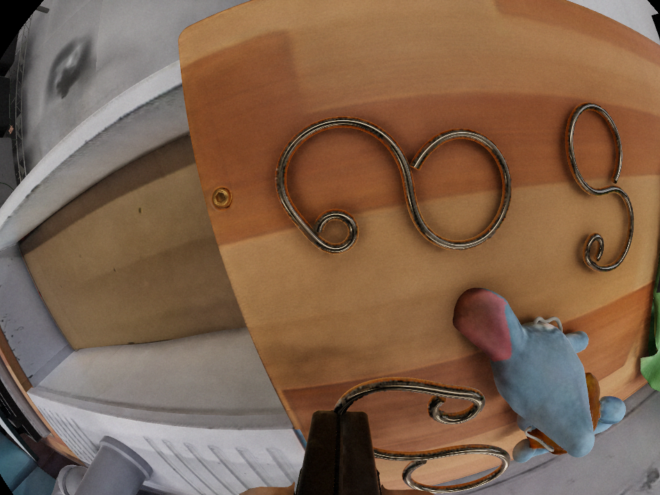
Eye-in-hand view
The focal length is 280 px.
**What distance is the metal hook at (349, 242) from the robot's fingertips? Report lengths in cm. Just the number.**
5.3

